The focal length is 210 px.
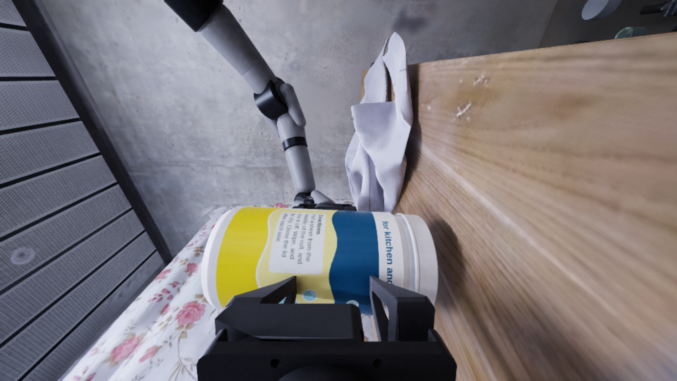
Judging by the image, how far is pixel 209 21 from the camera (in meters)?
0.40

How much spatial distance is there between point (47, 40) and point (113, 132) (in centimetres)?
46.9

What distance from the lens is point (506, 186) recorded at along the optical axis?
0.478 ft

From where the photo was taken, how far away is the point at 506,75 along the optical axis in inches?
5.82

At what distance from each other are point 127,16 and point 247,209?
1503 mm

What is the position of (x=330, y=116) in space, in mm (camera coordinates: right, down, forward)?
(-49, -435, 1227)

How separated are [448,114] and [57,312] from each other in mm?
1951

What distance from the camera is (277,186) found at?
146.9cm

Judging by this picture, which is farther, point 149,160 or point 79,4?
point 149,160

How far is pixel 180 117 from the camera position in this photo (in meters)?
1.25

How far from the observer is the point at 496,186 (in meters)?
0.15

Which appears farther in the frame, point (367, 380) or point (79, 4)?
point (79, 4)

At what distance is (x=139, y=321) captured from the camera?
0.68 metres

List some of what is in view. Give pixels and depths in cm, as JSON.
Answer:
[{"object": "light grey cloth", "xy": [389, 124], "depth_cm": 37.2}]

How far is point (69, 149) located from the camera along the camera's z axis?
113.1 centimetres

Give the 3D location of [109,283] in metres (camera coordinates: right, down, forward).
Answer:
(-1.473, 0.597, 1.336)

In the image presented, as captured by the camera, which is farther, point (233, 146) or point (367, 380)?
point (233, 146)

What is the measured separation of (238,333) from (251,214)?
13.0cm
